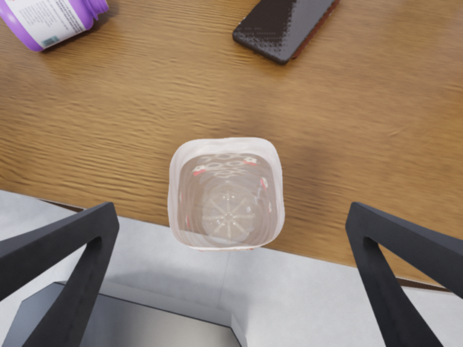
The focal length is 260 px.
Operator: Work out how far the gripper fingertips are from the clear plastic cup seen at (205, 183).
(1) 24.2 cm
(2) 11.2 cm
(3) 52.5 cm
(4) 5.2 cm
Robot: 2
Operator: Could you estimate how far the spot at (66, 24) is from the fingertips of the gripper?
(1) 17.3 cm
(2) 30.3 cm
Robot: 2
Operator: Operator check: the spot at (245, 23) left or right of TCP?
(1) right
(2) left
Robot: 1
